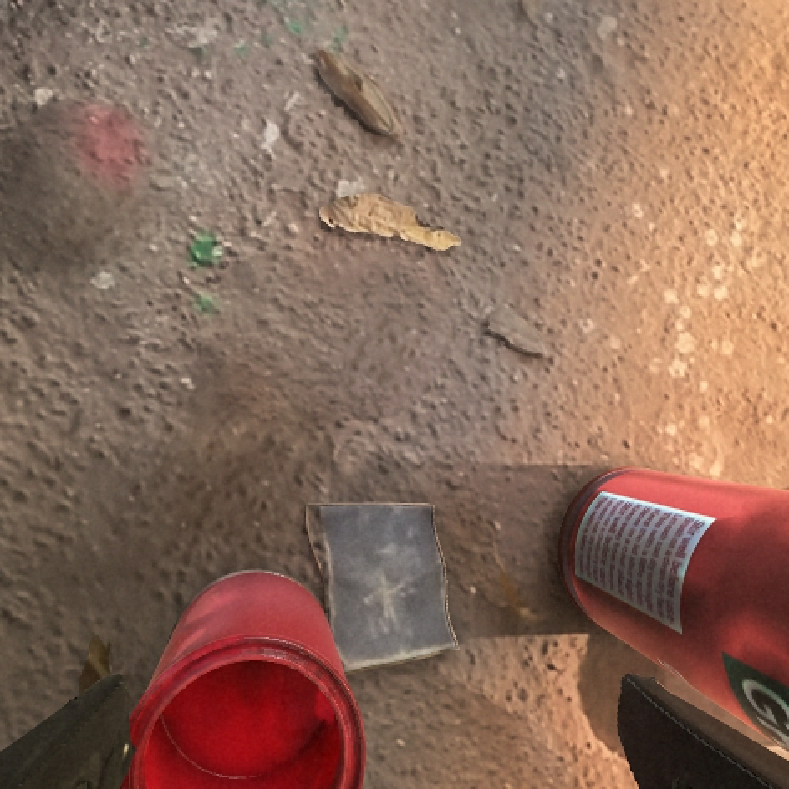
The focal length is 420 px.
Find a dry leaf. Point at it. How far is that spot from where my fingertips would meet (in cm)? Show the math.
Where the fingertips would meet: pixel (374, 703), depth ≈ 7.8 cm
Dry leaf: pixel (370, 208), depth ≈ 22.2 cm
Forward = object depth - fingertip depth = 22.2 - 7.8 = 14.4 cm
Right of the fingertips ≈ 1.0 cm
Down from the fingertips ≈ -15.4 cm
Straight-line distance = √(forward² + right² + down²) = √(14.4² + 1.0² + (-15.4)²) = 21.1 cm
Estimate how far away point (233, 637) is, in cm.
13.8
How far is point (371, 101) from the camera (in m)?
0.226
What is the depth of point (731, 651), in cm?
13.6
